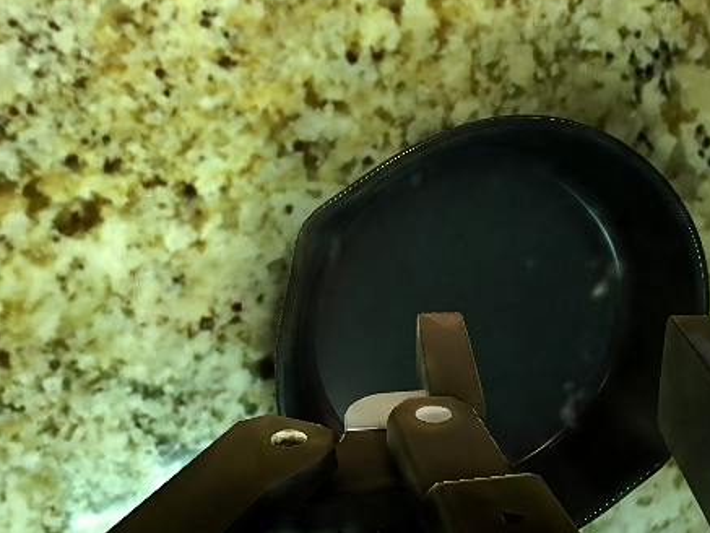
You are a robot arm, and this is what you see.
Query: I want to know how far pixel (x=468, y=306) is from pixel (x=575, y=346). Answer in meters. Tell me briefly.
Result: Pixel (x=468, y=306) and pixel (x=575, y=346) are 0.049 meters apart.
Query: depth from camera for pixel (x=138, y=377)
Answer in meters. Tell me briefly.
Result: The depth of pixel (x=138, y=377) is 0.323 meters.
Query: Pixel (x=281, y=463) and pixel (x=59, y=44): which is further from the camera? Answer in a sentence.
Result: In terms of distance to the camera, between pixel (x=281, y=463) and pixel (x=59, y=44) the larger belongs to pixel (x=59, y=44).
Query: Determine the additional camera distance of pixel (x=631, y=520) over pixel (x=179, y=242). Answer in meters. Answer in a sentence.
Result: Along the optical axis, pixel (x=631, y=520) lies beyond pixel (x=179, y=242) by 0.089 meters.
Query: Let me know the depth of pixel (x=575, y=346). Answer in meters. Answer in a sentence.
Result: In this image, the depth of pixel (x=575, y=346) is roughly 0.369 meters.
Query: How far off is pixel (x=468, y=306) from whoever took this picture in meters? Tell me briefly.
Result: The distance between the lens and pixel (x=468, y=306) is 0.350 meters.
